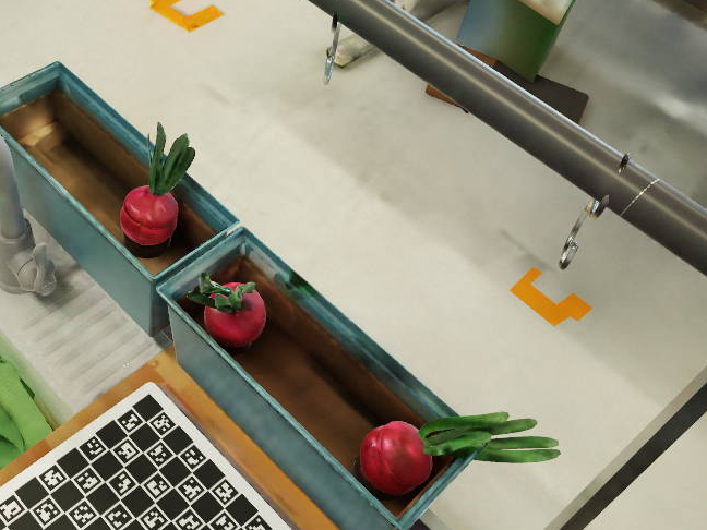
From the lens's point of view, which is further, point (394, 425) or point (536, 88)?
point (536, 88)

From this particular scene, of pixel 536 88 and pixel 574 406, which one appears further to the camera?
pixel 536 88

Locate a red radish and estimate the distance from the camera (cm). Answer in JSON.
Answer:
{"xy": [394, 473], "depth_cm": 65.8}

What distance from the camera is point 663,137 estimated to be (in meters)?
2.099

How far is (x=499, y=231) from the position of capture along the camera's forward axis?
1823 millimetres

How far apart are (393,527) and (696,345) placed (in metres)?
1.254

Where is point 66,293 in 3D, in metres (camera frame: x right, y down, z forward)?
(-0.288, 0.029, 0.867)

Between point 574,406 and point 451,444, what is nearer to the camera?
point 451,444

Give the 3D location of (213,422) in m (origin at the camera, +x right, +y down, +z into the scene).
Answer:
(-0.130, 0.144, 0.821)

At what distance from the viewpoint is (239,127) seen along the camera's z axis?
185.8 cm

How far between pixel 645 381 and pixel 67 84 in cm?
121.8

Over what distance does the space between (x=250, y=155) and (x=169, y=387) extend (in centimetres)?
104.2

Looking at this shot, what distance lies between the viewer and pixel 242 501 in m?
0.743

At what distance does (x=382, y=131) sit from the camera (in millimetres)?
1934

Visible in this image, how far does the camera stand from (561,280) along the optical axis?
1.777 metres

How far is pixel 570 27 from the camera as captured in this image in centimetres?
229.9

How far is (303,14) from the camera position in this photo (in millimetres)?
2133

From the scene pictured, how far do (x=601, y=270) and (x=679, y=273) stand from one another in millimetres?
161
